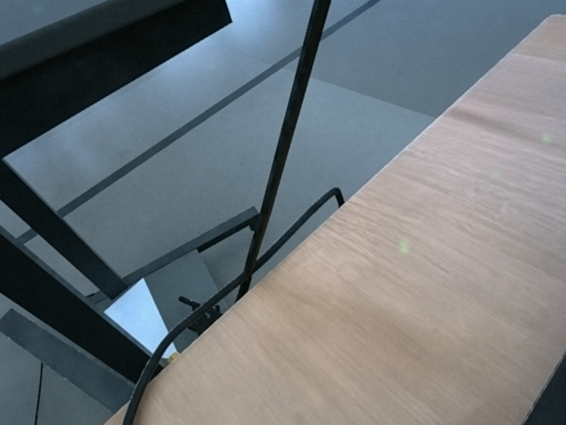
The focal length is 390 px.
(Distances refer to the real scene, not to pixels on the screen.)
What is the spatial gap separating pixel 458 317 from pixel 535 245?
0.152 ft

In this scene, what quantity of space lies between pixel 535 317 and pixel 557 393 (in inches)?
1.53

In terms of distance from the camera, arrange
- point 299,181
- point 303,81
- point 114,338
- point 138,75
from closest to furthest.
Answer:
1. point 303,81
2. point 138,75
3. point 114,338
4. point 299,181

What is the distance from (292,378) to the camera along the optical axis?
14.4cm

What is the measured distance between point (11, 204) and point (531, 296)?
3.293 feet

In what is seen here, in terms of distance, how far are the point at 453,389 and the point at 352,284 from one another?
0.174ft

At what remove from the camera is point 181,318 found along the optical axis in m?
1.059

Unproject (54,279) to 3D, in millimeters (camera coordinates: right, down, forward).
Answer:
(-354, 103, 600)

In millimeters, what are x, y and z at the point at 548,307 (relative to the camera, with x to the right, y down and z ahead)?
(96, 34, 139)

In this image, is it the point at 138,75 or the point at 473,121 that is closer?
the point at 473,121

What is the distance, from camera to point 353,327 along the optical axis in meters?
0.152

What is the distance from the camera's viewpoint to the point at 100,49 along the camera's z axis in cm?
31.6

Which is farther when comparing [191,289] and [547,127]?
[191,289]

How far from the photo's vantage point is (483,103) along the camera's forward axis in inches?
8.76

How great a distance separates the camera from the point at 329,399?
13.6 cm

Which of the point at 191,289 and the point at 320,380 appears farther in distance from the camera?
the point at 191,289

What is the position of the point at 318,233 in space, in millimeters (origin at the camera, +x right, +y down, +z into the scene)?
(17, 10, 187)

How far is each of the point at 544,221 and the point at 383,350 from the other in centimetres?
8.9

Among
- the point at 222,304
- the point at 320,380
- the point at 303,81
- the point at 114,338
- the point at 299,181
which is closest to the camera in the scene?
the point at 303,81

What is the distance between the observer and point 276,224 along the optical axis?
1.324 m

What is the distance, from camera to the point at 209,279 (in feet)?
3.692

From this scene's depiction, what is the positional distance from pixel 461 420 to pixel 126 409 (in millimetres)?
122

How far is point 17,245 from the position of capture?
21.68 inches
